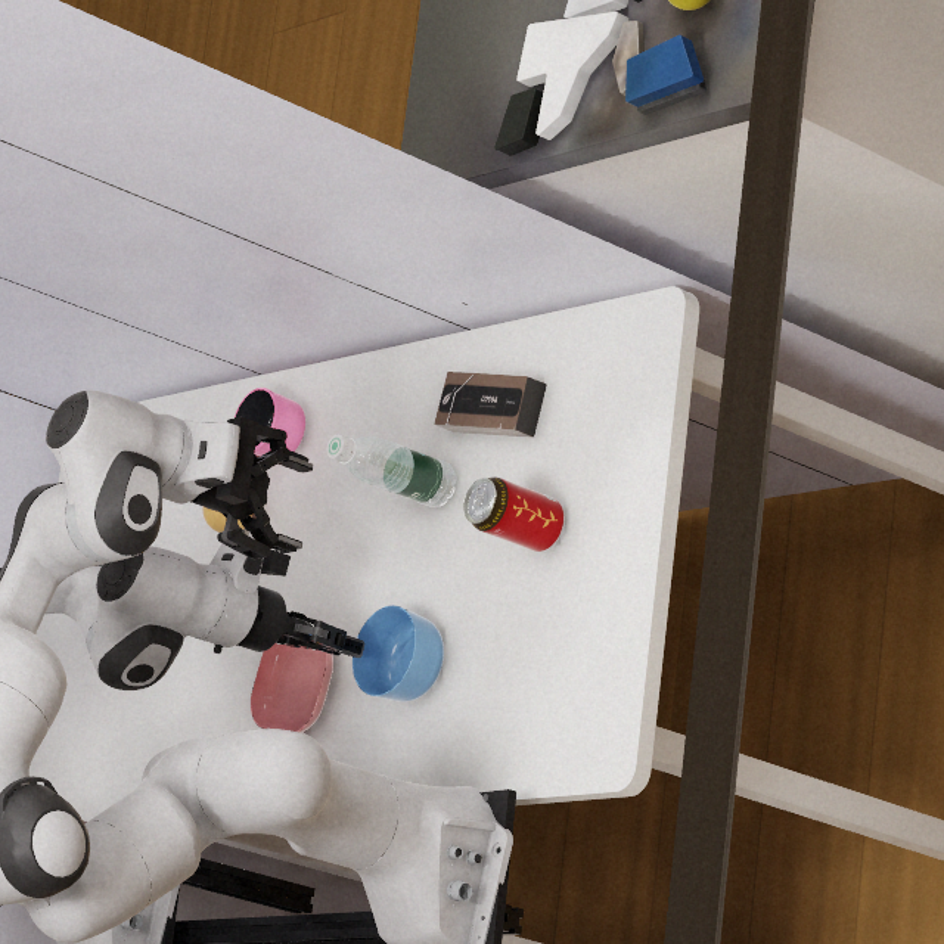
| the red drink can est. width (metres) | 0.07 |
| true width of the blue block near (680,75) (metres) | 0.07 |
| the red drink can long side (metres) | 0.12 |
| the brown box grip opening (metres) | 0.07 |
